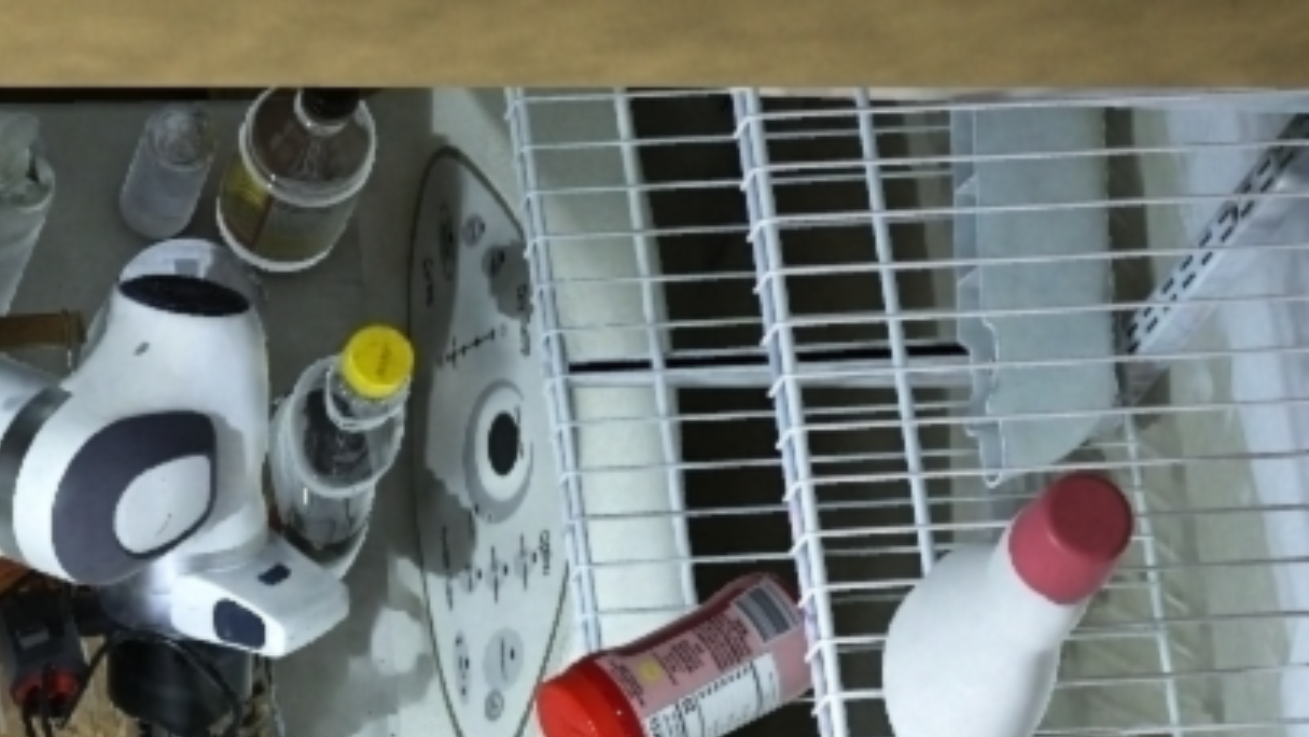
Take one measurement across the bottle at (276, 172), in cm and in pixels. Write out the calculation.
True size ≈ 7.3 cm
Edge pixels: (229, 155), (355, 200)
Size in pixels = √((355 - 229)² + (200 - 155)²) = 134 px
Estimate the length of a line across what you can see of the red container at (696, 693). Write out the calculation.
True size ≈ 6.0 cm
Edge pixels: (678, 621), (732, 730)
Size in pixels = √((732 - 678)² + (730 - 621)²) = 122 px
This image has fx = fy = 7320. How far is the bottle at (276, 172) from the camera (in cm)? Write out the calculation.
Distance = focal length · true size / size in pixels = 7320 · 7.3 / 134 = 398.8 cm
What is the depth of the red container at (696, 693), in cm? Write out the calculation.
Distance = focal length · true size / size in pixels = 7320 · 6.0 / 122 = 360.0 cm
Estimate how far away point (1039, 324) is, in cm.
371.5
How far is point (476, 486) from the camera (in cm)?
391.9
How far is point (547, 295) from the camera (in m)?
3.707
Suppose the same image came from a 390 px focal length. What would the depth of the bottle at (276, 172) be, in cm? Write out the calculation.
Distance = focal length · true size / size in pixels = 390 · 7.3 / 134 = 21.2 cm
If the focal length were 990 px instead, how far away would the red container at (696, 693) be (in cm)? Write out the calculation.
Distance = focal length · true size / size in pixels = 990 · 6.0 / 122 = 48.7 cm
